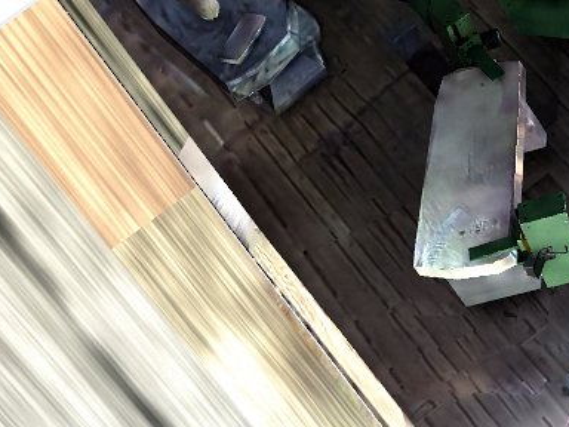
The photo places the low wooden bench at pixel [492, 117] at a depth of 15.3ft.
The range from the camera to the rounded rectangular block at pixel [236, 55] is 16.7ft.
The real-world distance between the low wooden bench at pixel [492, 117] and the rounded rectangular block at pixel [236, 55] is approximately 2.0ft.
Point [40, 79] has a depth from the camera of 11.9ft.
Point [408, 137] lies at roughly 16.2ft from the camera.
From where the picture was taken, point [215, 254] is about 12.8ft away.
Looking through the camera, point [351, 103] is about 16.6ft away.
